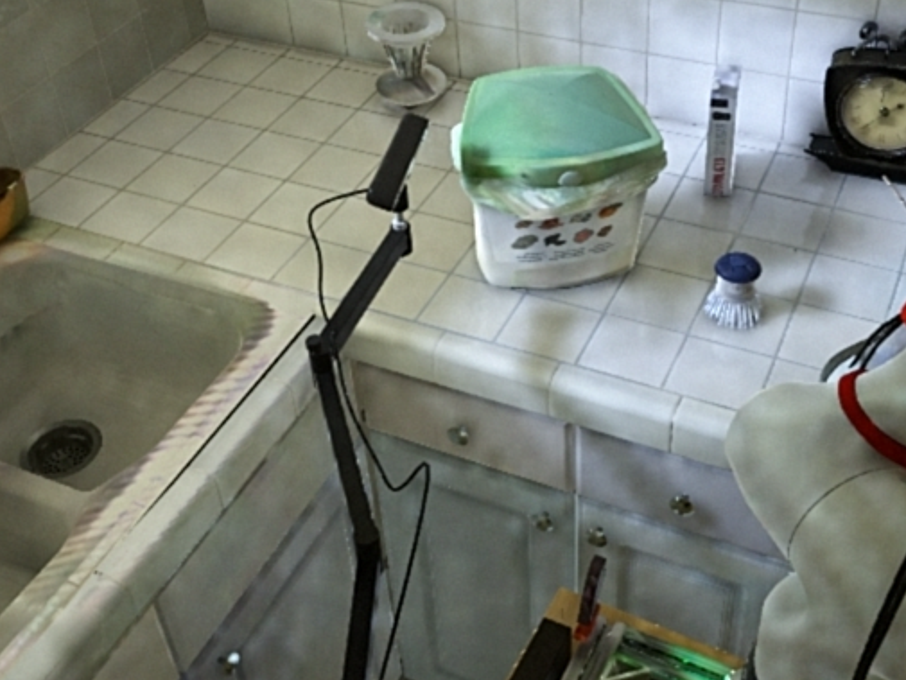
Question: Please estimate how far the orange-brown container at 2,212 lies from the green-lidded tub at 512,144.
Answer: About 78 cm.

Question: 20 cm wide hole, the green-lidded tub at 512,144 pass or not
Answer: No.

Question: Please tell me the depth of the green-lidded tub at 512,144 as seen from the camera.
Answer: About 146 cm.

